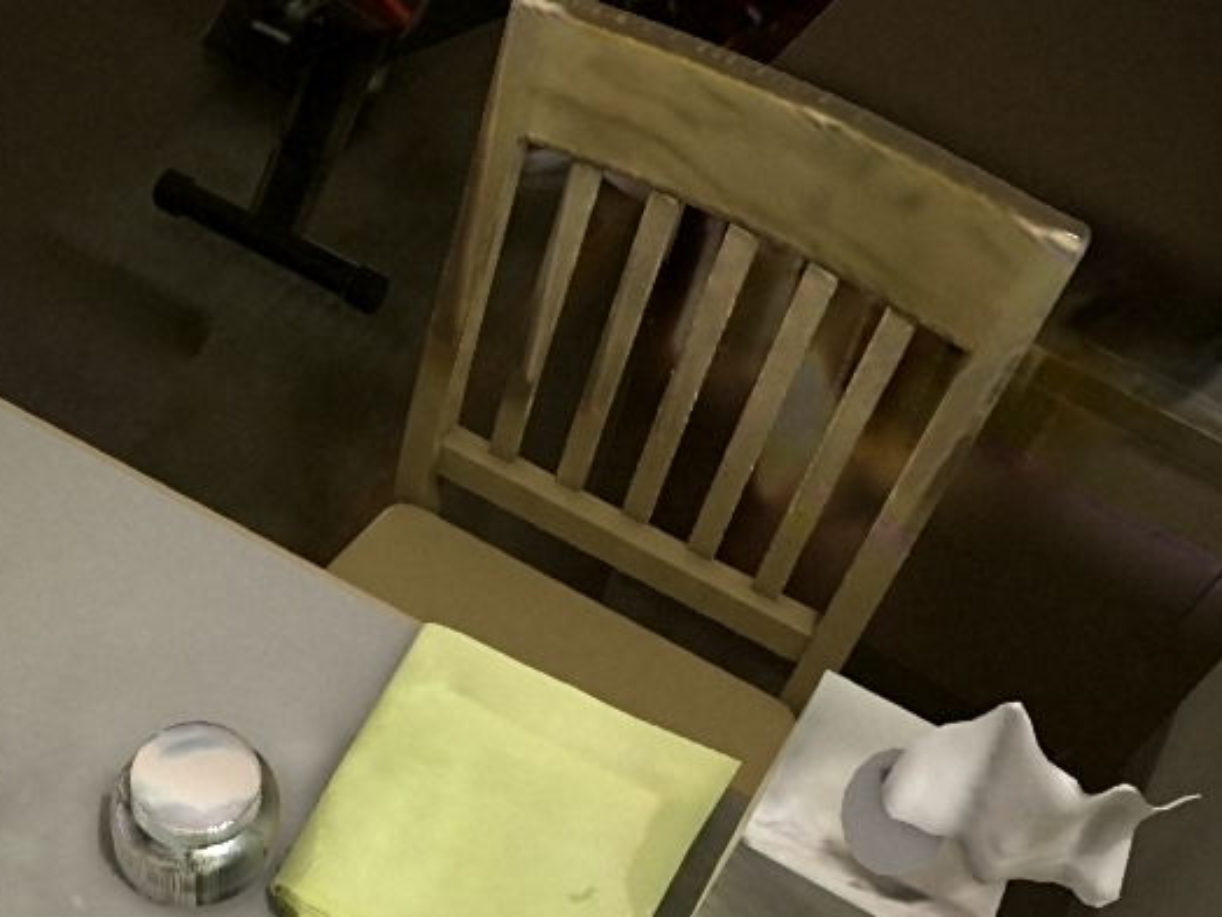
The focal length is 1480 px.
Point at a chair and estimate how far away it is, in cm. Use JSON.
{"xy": [1010, 260], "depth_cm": 95.9}
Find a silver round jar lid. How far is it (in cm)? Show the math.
Position in the image: (213, 768)
Edges: (131, 782), (261, 782)
Size in the image = 261 - 131 = 130 px
True size ≈ 6.0 cm
Distance from the camera = focal length * true size / size in the image = 1480 * 6.0 / 130 = 68.3 cm
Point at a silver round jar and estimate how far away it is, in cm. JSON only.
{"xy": [204, 864], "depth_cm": 69.2}
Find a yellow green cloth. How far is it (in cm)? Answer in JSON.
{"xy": [446, 864], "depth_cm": 73.0}
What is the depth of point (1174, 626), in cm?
132.3
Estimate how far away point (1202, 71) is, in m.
1.45
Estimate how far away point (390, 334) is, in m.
2.10
